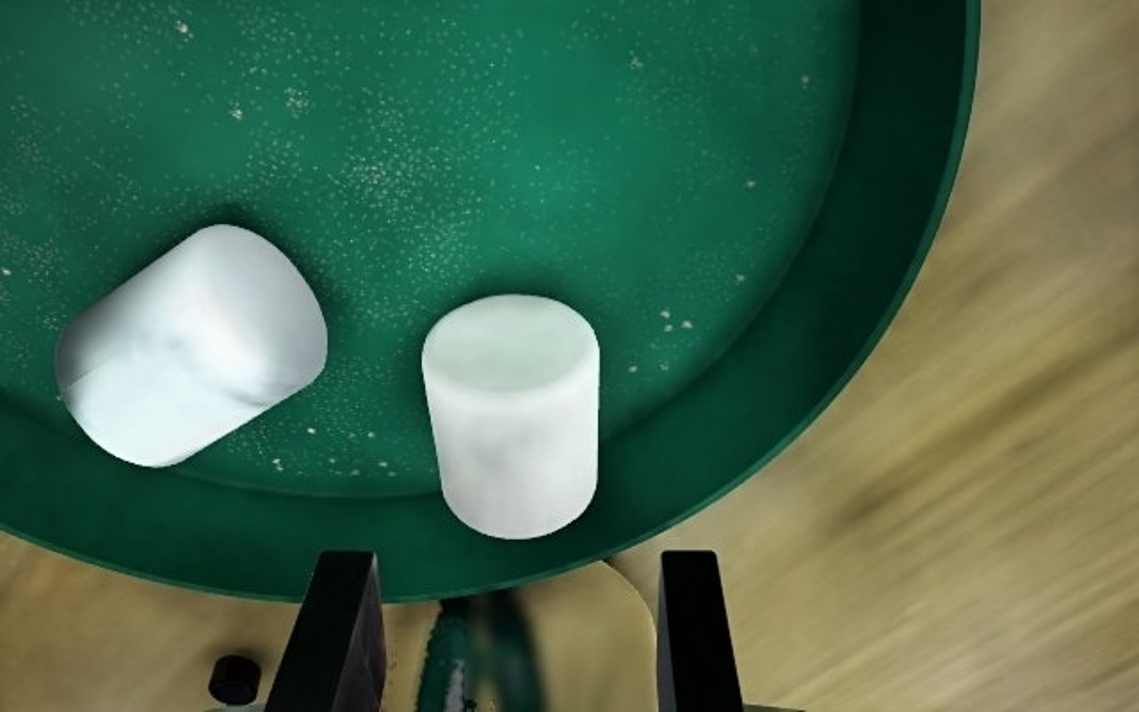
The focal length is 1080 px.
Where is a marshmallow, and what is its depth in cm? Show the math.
Position in the image: (525, 364)
Opposite edges: (510, 294), (510, 539)
Apparent size = 539 - 294 = 245 px
Actual size ~ 4.0 cm
Depth = focal length * actual size / apparent size = 1080 * 4.0 / 245 = 17.6 cm
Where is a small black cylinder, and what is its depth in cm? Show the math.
Position in the image: (234, 680)
Opposite edges: (212, 674), (259, 686)
Apparent size = sqrt((259 - 212)**2 + (686 - 674)**2) = 49 px
Actual size ~ 1.1 cm
Depth = focal length * actual size / apparent size = 1080 * 1.1 / 49 = 24.2 cm
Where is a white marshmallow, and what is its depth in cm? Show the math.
Position in the image: (239, 337)
Opposite edges: (79, 423), (301, 276)
Apparent size = sqrt((301 - 79)**2 + (423 - 276)**2) = 266 px
Actual size ~ 3.9 cm
Depth = focal length * actual size / apparent size = 1080 * 3.9 / 266 = 15.8 cm
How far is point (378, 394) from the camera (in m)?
0.192
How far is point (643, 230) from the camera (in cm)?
17.1
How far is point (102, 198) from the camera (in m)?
0.167
